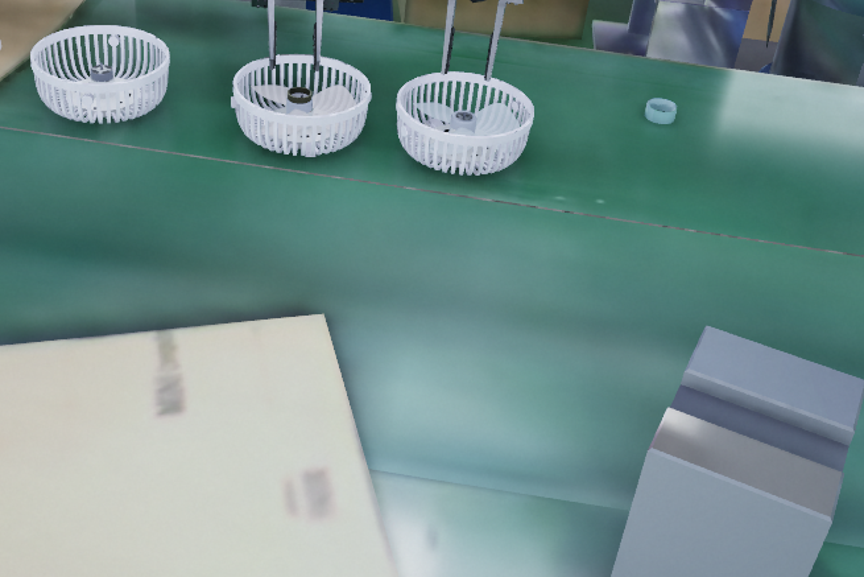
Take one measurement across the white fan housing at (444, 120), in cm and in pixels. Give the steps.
Actual size ≈ 15.0 cm
Opposite edges: (397, 115), (528, 131)
Size in the image = √((528 - 397)² + (131 - 115)²) = 132 px
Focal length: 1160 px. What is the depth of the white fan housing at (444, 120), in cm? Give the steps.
Depth = focal length · actual size / size in the image = 1160 · 15.0 / 132 = 131.8 cm
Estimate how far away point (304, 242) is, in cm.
119.0
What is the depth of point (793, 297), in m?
1.180
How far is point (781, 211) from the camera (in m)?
1.310
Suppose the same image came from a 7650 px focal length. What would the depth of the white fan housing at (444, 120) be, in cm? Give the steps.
Depth = focal length · actual size / size in the image = 7650 · 15.0 / 132 = 869.3 cm
